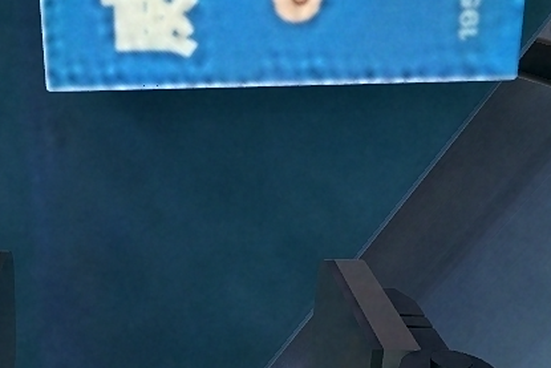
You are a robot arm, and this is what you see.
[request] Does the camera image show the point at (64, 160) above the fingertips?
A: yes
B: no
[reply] A
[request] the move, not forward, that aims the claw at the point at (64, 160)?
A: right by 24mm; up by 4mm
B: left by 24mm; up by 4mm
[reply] B
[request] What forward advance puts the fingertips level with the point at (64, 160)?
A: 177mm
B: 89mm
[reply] B
